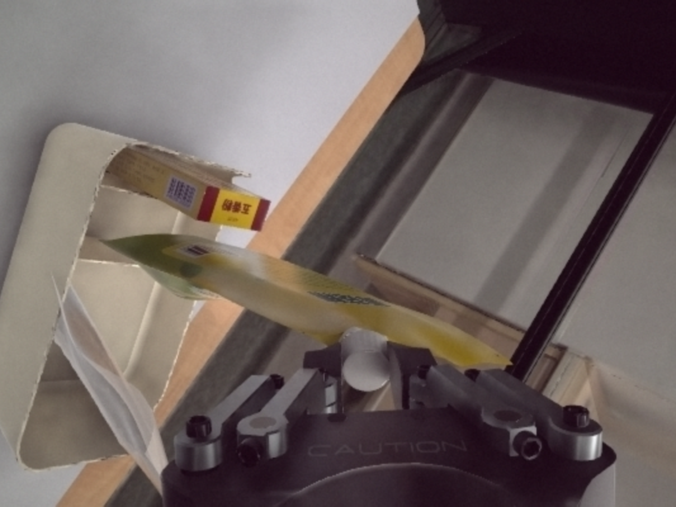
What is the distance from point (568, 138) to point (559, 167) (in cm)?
10.1

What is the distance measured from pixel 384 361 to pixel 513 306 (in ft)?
4.36

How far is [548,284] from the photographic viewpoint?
4.774 ft

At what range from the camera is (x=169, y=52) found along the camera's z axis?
439mm

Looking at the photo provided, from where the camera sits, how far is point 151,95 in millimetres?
441

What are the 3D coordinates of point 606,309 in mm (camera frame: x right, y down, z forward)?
(639, 134, 1366)

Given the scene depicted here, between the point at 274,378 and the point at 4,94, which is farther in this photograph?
the point at 4,94

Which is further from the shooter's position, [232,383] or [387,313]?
[232,383]

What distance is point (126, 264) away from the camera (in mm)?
408

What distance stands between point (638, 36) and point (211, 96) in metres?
1.21

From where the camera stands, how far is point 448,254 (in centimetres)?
161.8

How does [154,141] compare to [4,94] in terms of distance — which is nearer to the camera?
[4,94]

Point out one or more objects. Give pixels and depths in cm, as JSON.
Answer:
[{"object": "yellow spouted pouch", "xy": [329, 316], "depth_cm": 25.4}]

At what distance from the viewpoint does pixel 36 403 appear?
43.8cm

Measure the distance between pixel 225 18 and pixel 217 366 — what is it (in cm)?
117.5

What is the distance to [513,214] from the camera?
62.63 inches

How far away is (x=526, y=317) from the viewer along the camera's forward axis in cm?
143.8

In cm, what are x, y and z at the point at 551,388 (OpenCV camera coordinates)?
(49.8, 31.6, 134.3)
